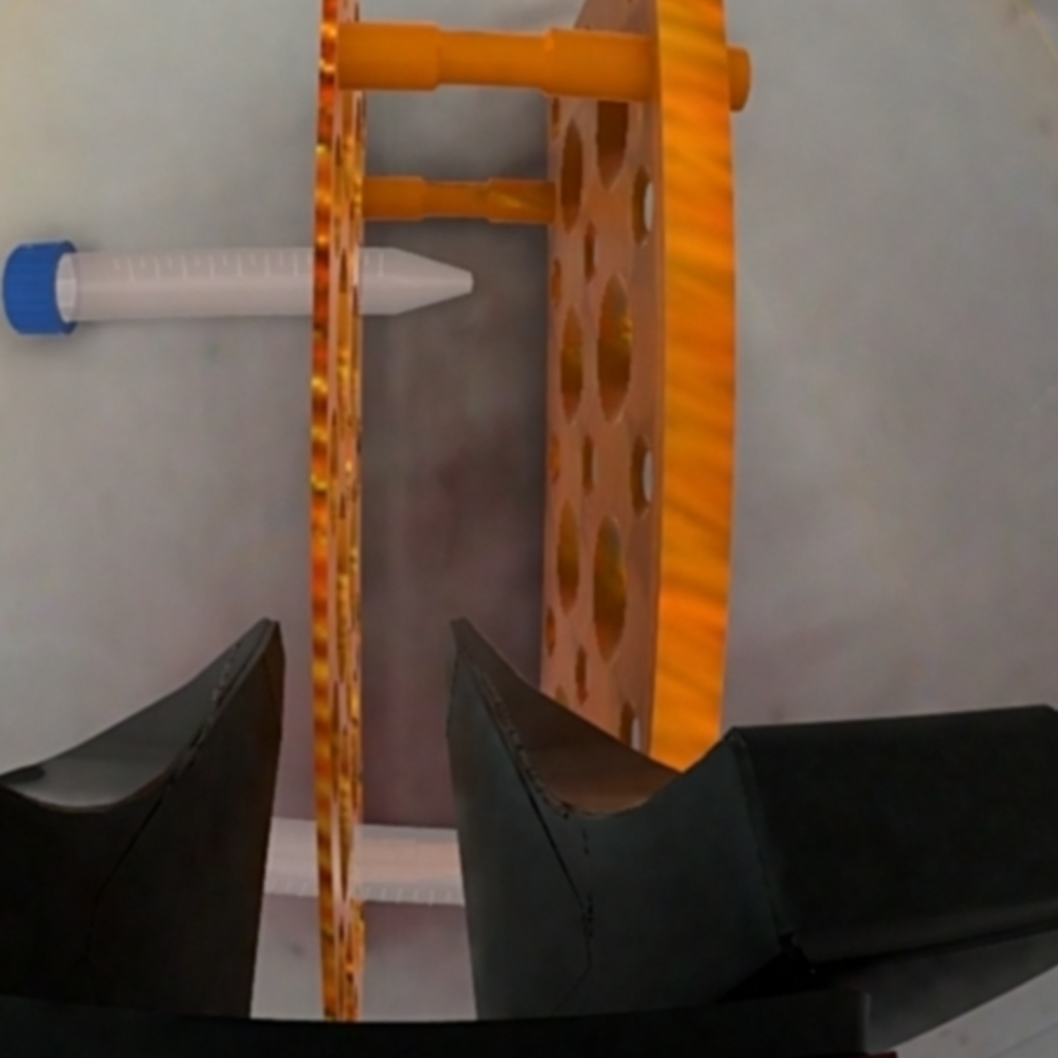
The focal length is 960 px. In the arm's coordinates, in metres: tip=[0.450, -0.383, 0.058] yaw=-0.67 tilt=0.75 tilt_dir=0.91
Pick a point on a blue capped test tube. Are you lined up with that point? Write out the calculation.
Blue capped test tube: pixel (132, 292)
Where the gripper would land if lowered vertically: (374, 547)
Offset right in the image ≈ -0.053 m
Offset up in the image ≈ 0.057 m
Image right, in the arm's axes = (cos(yaw), sin(yaw)) = (cos(-0.67), sin(-0.67)) = (0.784, -0.621)
Image up, in the arm's axes = (-sin(yaw), cos(yaw)) = (0.621, 0.784)
Move = offset right · image right + offset up · image up = -0.053 · (0.784, -0.621) + 0.057 · (0.621, 0.784) = (-0.006, 0.078) m
Goal = tip + move = (0.450, -0.383) + (-0.006, 0.078) = (0.444, -0.305) m
Length of the move = √((-0.006)² + 0.078²) = 0.078 m
Lined up (within 0.02 m)? 0.078 ≥ 0.02, so no
